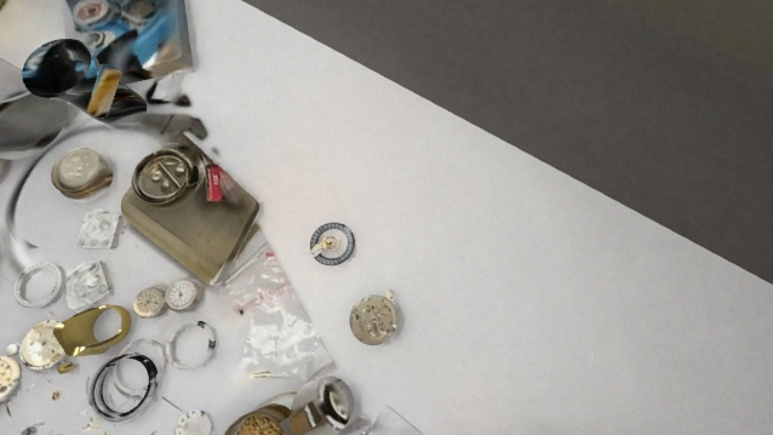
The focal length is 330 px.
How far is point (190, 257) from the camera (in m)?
0.185
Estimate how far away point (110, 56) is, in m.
0.215
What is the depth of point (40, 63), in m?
0.180
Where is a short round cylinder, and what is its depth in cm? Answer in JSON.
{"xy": [81, 175], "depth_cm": 19.3}
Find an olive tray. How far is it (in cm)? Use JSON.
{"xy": [167, 212], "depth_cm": 19.2}
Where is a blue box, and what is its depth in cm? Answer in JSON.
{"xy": [118, 17], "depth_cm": 22.0}
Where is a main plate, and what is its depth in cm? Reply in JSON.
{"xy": [381, 314], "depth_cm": 17.7}
